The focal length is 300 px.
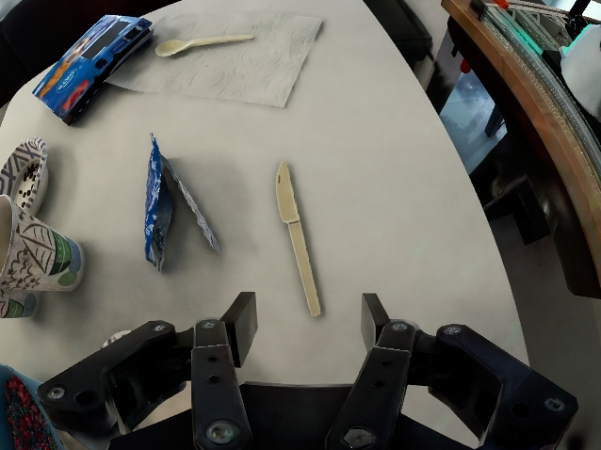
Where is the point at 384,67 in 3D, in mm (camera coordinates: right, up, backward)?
(101, 193, -315)

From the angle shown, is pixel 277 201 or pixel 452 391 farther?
pixel 277 201

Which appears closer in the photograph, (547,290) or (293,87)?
(293,87)

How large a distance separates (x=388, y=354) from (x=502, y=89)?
532mm

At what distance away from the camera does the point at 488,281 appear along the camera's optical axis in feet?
0.77

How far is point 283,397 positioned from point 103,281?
0.29m

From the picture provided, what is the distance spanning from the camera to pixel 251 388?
70 millimetres

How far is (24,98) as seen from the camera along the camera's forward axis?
0.39 m

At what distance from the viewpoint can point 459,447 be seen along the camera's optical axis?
4.3 centimetres

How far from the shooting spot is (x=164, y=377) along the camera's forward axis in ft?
0.30

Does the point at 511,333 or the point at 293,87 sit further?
the point at 293,87

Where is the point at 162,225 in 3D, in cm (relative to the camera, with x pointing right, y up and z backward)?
(-13.7, -0.1, -27.1)

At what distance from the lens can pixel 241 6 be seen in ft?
1.24

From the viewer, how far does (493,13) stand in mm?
331

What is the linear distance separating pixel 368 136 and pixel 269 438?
0.928 ft

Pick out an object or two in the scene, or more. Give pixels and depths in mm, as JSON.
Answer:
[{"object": "paper cup", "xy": [6, 237], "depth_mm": 202}, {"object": "white paper napkin", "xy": [249, 68], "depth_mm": 327}, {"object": "blue snack box", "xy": [116, 44], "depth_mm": 321}, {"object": "snack wrapper", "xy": [157, 223], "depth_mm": 271}, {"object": "cream knife", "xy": [285, 202], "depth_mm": 268}, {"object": "cream spoon", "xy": [164, 47], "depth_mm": 348}]

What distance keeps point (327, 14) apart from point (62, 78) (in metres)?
0.42

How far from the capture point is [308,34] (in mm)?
338
